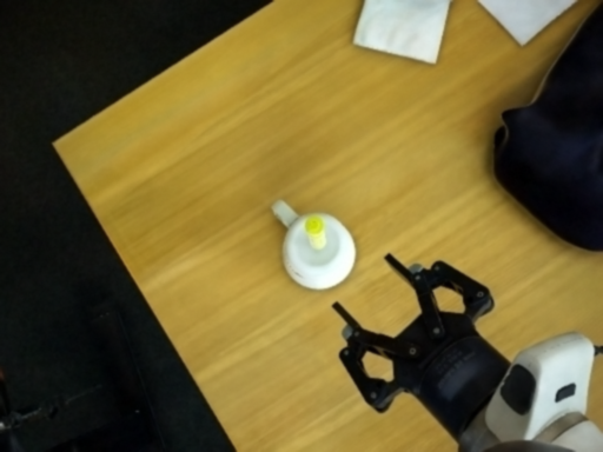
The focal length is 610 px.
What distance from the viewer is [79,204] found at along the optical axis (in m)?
1.60

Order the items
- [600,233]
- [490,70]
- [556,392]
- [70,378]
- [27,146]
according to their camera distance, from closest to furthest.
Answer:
[556,392] < [600,233] < [490,70] < [70,378] < [27,146]

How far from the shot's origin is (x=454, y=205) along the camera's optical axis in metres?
0.80

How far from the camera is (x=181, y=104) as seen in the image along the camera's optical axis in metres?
0.84

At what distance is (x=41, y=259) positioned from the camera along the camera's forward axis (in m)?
1.58

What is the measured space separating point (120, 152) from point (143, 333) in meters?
0.80

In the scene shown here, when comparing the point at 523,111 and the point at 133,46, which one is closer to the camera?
the point at 523,111

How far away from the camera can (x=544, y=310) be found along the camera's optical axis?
769 millimetres

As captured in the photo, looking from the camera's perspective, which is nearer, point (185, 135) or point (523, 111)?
point (523, 111)

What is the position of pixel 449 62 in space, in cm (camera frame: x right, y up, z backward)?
(20.3, 22.4, -83.2)

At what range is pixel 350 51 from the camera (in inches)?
33.20

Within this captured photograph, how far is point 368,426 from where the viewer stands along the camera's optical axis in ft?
2.49

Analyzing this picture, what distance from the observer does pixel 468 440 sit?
43.6 centimetres

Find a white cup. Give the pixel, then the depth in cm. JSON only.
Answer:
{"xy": [337, 267], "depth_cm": 71.0}

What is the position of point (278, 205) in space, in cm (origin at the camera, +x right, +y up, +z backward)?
(-2.8, 2.5, -74.8)

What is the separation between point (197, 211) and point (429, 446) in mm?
424

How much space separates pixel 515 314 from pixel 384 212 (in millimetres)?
210

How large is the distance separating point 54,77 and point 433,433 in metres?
1.41
